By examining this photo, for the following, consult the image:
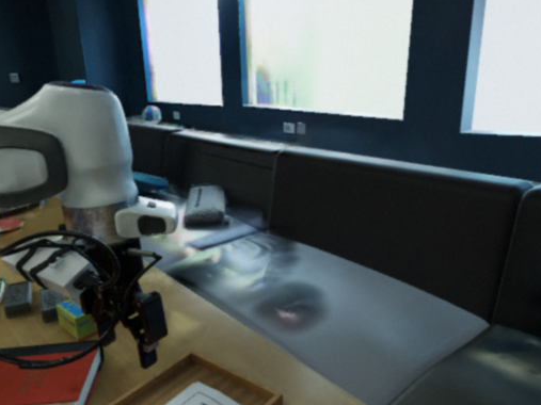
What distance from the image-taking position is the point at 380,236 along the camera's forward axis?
71.81 inches

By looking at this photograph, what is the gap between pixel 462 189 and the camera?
1572 millimetres

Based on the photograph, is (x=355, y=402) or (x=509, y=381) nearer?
(x=355, y=402)

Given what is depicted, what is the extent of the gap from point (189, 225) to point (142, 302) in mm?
1777

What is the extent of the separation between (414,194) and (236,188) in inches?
44.40

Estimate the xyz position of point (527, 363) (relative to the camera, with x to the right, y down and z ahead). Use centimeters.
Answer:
(70.4, 44.3, 123.5)

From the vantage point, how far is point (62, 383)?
26.44 inches

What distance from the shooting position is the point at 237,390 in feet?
2.334

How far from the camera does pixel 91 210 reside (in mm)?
481

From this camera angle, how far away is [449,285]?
5.274ft

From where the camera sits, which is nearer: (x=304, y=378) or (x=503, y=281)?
(x=304, y=378)

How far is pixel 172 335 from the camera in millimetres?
884

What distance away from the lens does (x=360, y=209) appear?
1.898 m

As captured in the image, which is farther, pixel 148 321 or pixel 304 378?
pixel 304 378

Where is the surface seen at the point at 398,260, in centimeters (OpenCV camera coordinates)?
(50.1, 22.9, 176.3)

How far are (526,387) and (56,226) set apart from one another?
1.497 m

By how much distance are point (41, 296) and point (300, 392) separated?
64.0 centimetres
